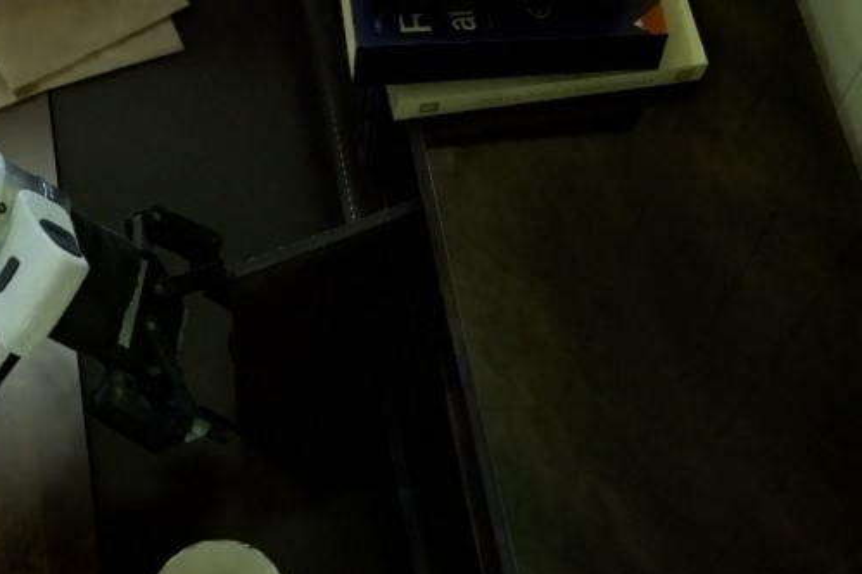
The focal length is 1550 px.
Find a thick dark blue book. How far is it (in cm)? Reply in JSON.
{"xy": [545, 45], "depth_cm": 93.0}
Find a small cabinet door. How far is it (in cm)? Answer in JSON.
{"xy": [301, 289], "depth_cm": 99.3}
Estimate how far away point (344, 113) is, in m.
1.264
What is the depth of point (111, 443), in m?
1.143
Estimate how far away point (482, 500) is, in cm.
98.9
